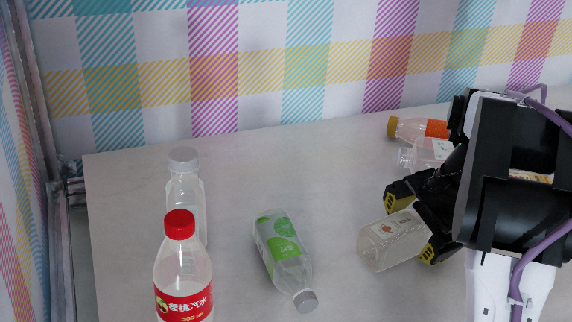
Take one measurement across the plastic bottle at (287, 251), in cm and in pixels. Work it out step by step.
Actual span ≈ 6.3 cm
Edge pixels: (264, 262), (303, 245)
Span in pixels = √((303 − 264)² + (262 − 245)²) = 43 px
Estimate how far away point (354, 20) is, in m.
1.068
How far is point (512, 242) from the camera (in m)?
0.470
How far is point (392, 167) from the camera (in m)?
1.058
